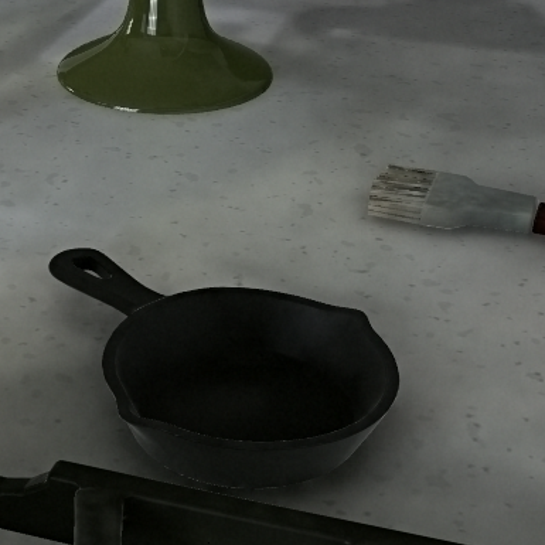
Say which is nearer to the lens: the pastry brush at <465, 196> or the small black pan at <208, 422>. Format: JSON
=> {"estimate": "small black pan"}
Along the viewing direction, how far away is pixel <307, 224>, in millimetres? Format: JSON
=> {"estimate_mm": 554}
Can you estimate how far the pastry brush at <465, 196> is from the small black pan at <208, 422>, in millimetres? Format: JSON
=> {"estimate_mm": 193}
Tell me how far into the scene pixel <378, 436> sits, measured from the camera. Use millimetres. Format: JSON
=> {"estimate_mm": 424}
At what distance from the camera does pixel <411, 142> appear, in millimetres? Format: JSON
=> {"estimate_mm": 636}
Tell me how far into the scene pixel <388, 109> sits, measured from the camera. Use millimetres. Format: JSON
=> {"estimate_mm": 671}
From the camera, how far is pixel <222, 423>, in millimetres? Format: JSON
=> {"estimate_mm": 420}
